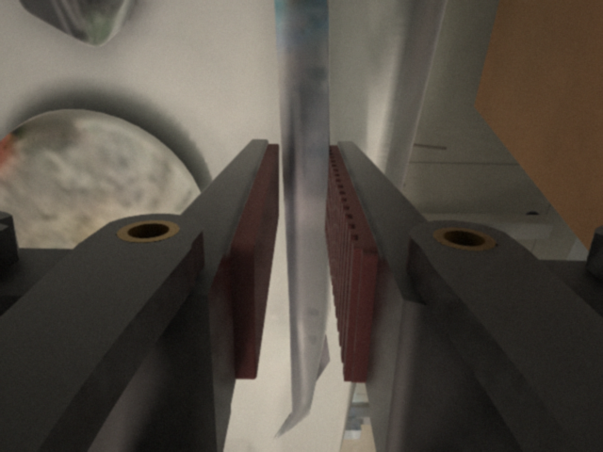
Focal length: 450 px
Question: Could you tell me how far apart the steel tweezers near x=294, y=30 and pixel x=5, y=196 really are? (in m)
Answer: 0.118 m

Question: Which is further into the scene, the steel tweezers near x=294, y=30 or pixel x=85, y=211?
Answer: Pixel x=85, y=211

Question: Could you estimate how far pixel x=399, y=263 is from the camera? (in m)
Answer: 0.050 m

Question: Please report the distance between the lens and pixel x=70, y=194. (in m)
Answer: 0.149 m

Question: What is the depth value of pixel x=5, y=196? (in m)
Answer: 0.151 m

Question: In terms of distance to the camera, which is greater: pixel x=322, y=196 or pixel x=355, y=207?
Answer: Pixel x=322, y=196

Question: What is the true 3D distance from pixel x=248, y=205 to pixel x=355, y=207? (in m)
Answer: 0.017 m

